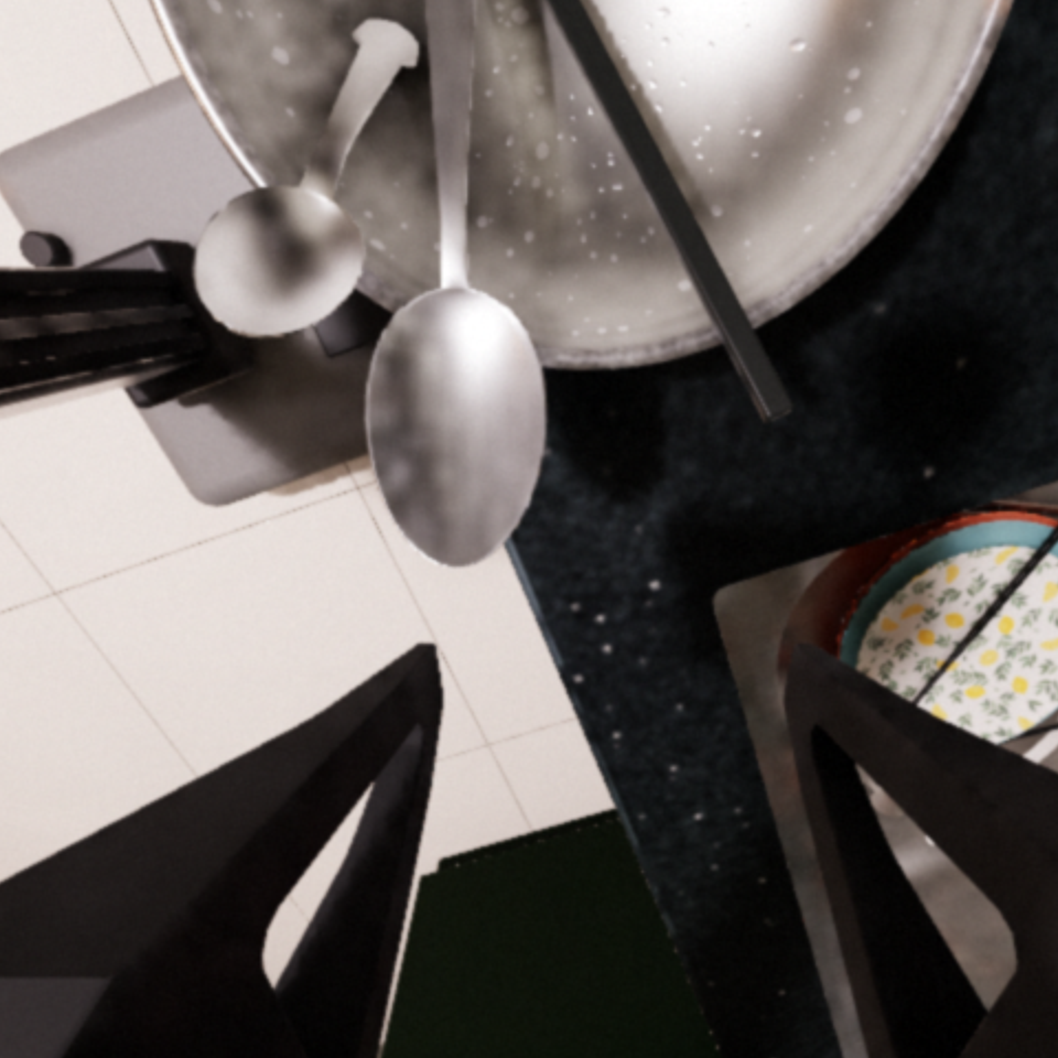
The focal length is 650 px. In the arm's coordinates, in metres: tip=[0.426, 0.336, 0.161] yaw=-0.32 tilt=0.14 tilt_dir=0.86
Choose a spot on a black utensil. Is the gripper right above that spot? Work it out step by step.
Black utensil: pixel (585, 34)
Where the gripper would land: (581, 463)
Gap right in the picture ≈ -0.001 m
Gap up in the picture ≈ 0.120 m
Picture right, in the arm's axes = (cos(yaw), sin(yaw)) = (cos(-0.32), sin(-0.32)) = (0.949, -0.315)
Picture up, in the arm's axes = (-sin(yaw), cos(yaw)) = (0.315, 0.949)
Move = gap right * picture right + gap up * picture up = -0.001 * (0.949, -0.315) + 0.120 * (0.315, 0.949) = (0.037, 0.114) m
New position = tip + move = (0.426, 0.336) + (0.037, 0.114) = (0.463, 0.450) m
Length of the move = sqrt(0.037^2 + 0.114^2) = 0.120 m
Lined up (within 0.02 m)? 0.120 >= 0.02, so no
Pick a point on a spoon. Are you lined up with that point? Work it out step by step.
Spoon: pixel (263, 254)
Where the gripper would land: (581, 463)
Gap right in the picture ≈ -0.073 m
Gap up in the picture ≈ 0.071 m
Picture right, in the arm's axes = (cos(yaw), sin(yaw)) = (cos(-0.32), sin(-0.32)) = (0.949, -0.315)
Picture up, in the arm's axes = (-sin(yaw), cos(yaw)) = (0.315, 0.949)
Move = gap right * picture right + gap up * picture up = -0.073 * (0.949, -0.315) + 0.071 * (0.315, 0.949) = (-0.047, 0.090) m
New position = tip + move = (0.426, 0.336) + (-0.047, 0.090) = (0.379, 0.426) m
Length of the move = sqrt((-0.047)^2 + 0.090^2) = 0.102 m
Lined up (within 0.02 m)? 0.102 >= 0.02, so no
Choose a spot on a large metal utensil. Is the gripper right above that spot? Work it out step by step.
Large metal utensil: pixel (446, 393)
Where the gripper would land: (581, 463)
Gap right in the picture ≈ -0.036 m
Gap up in the picture ≈ 0.040 m
Picture right, in the arm's axes = (cos(yaw), sin(yaw)) = (cos(-0.32), sin(-0.32)) = (0.949, -0.315)
Picture up, in the arm's axes = (-sin(yaw), cos(yaw)) = (0.315, 0.949)
Move = gap right * picture right + gap up * picture up = -0.036 * (0.949, -0.315) + 0.040 * (0.315, 0.949) = (-0.022, 0.049) m
New position = tip + move = (0.426, 0.336) + (-0.022, 0.049) = (0.404, 0.385) m
Length of the move = sqrt((-0.022)^2 + 0.049^2) = 0.054 m
Lined up (within 0.02 m)? 0.054 >= 0.02, so no
